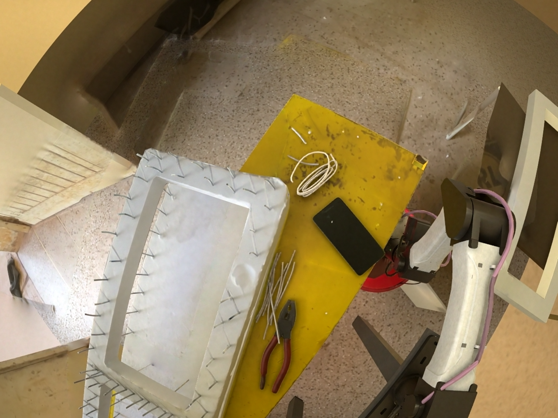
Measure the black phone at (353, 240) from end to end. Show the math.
Actual size ≈ 14.5 cm
Edge pixels: (325, 207), (373, 265)
Apparent size = √((373 - 325)² + (265 - 207)²) = 75 px
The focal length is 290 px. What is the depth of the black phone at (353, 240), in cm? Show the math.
Distance from the camera = focal length · actual size / apparent size = 290 · 14.5 / 75 = 56.1 cm
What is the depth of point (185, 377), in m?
0.48
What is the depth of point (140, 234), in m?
0.43
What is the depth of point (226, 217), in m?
0.53
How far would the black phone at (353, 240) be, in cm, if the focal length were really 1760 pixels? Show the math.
Distance from the camera = focal length · actual size / apparent size = 1760 · 14.5 / 75 = 340.3 cm
